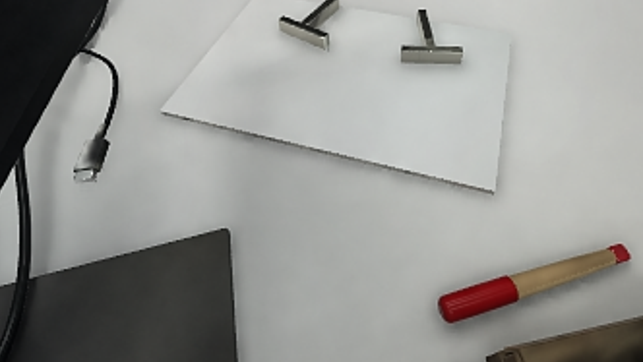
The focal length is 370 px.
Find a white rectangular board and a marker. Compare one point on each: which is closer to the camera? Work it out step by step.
White rectangular board: at (448, 97), depth ≈ 33.2 cm
Marker: at (611, 254), depth ≈ 23.9 cm
Depths: 23.9 < 33.2
Answer: marker
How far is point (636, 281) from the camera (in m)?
0.241
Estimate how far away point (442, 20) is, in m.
0.410
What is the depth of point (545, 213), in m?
0.270
